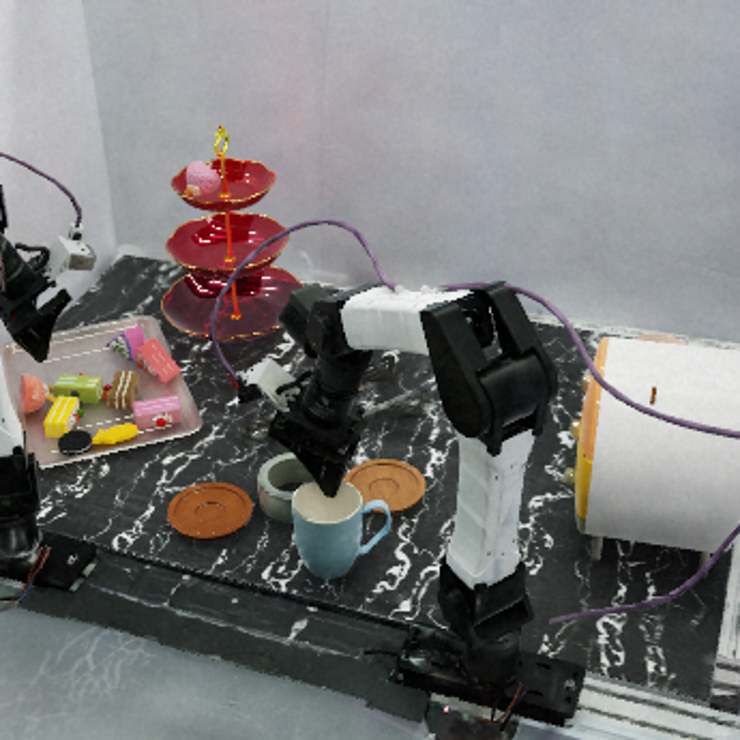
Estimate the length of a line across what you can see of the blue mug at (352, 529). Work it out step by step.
True size: about 11.9 cm
Edges: (294, 529), (389, 529)
Apparent size = 389 - 294 = 95 px
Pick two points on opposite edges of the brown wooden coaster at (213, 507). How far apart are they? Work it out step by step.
True size: about 11.2 cm
Edges: (167, 511), (252, 511)
Apparent size = 252 - 167 = 85 px
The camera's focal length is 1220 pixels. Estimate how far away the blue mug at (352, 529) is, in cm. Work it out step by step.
Distance = focal length * true size / apparent size = 1220 * 11.9 / 95 = 152.8 cm
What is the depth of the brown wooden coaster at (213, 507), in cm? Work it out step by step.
Distance = focal length * true size / apparent size = 1220 * 11.2 / 85 = 160.8 cm
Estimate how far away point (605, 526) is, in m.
1.418
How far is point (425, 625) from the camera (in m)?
1.388
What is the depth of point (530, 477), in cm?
163.0
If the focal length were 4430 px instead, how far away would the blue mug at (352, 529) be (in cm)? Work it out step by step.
Distance = focal length * true size / apparent size = 4430 * 11.9 / 95 = 554.9 cm
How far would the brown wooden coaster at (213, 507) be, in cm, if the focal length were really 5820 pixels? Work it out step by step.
Distance = focal length * true size / apparent size = 5820 * 11.2 / 85 = 766.9 cm
